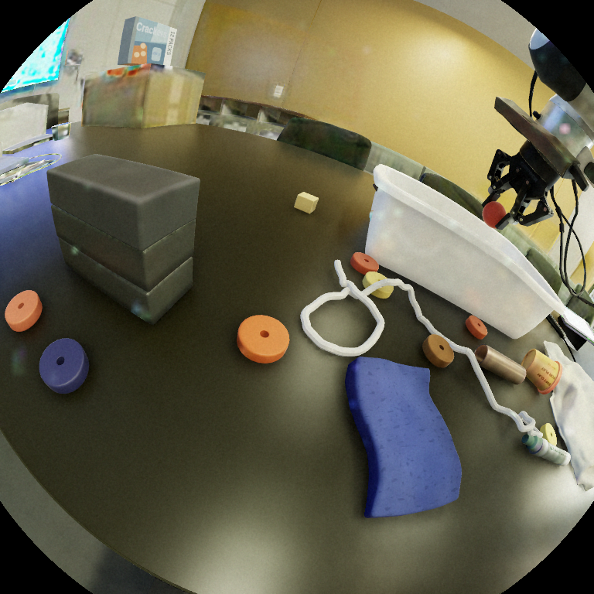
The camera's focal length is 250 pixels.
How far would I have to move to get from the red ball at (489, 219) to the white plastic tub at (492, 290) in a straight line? I'd say 14 centimetres.
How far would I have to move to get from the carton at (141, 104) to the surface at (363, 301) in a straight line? I'd say 112 centimetres.
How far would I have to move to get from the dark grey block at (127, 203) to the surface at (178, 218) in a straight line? I'd say 4 centimetres.
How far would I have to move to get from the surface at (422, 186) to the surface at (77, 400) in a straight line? I'd say 57 centimetres.
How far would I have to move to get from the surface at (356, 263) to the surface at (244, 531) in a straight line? I'd say 27 centimetres.
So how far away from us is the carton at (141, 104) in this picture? The camera is 64 centimetres from the carton at (141, 104).
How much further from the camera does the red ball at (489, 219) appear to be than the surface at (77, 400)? My estimate is 21 centimetres.
